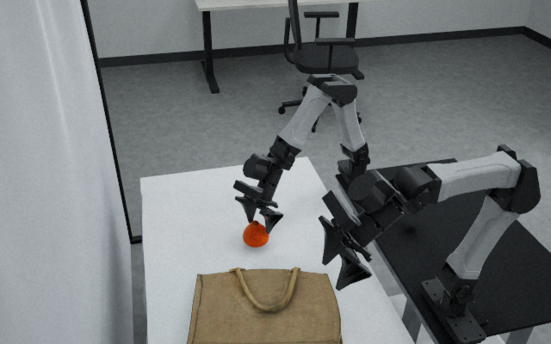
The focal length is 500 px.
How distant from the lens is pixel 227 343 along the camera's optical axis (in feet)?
4.018

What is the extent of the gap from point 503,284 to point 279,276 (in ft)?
2.016

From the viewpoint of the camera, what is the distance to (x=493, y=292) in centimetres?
135.0

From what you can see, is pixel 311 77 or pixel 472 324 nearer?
pixel 472 324

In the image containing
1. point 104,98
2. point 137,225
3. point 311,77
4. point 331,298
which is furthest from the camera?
point 137,225

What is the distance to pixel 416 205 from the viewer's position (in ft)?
3.135

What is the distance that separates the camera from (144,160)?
3340 millimetres

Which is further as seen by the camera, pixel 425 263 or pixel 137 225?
pixel 137 225

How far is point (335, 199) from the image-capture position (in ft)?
3.160

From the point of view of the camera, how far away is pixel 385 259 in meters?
1.500

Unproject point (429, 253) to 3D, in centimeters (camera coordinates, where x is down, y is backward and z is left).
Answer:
(23.9, -147.3, -45.1)

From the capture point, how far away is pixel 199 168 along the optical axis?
10.745 feet

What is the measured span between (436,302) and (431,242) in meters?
0.273

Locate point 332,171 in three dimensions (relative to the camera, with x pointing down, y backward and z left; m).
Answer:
(-0.003, -3.268, -0.373)

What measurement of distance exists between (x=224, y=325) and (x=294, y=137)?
55.3 cm

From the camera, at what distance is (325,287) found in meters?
1.408

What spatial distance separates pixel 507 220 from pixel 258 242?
73.7cm
